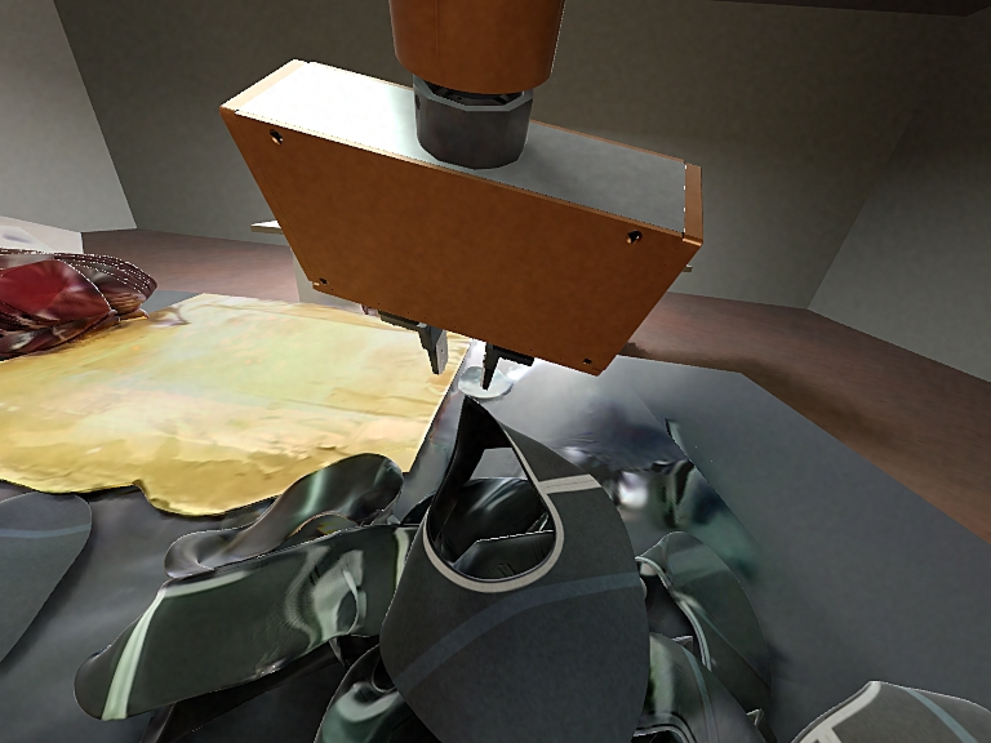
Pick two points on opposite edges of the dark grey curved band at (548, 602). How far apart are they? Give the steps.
True span ≈ 15.1 cm
Opposite edges: (409, 552), (650, 639)
Span in pixels = √((650 - 409)² + (639 - 552)²) = 256 px
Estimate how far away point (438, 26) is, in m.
0.075
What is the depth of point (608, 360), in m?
0.155
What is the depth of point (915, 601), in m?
0.376
